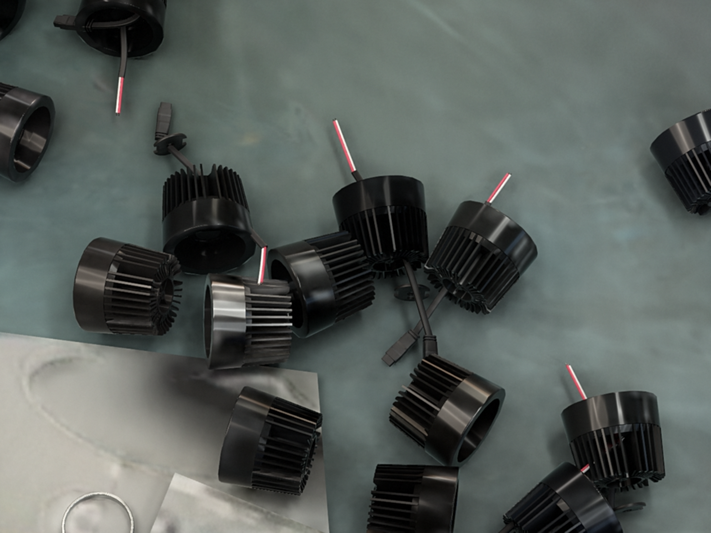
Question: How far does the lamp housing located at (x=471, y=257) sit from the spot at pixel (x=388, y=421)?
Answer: ~12 cm

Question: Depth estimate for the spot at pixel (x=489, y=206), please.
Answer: ~133 cm

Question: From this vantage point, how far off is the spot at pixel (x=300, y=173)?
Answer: ~140 cm

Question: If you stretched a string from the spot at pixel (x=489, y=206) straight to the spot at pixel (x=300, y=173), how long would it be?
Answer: ~14 cm

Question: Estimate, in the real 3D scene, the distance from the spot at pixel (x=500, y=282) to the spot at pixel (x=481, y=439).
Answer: ~10 cm

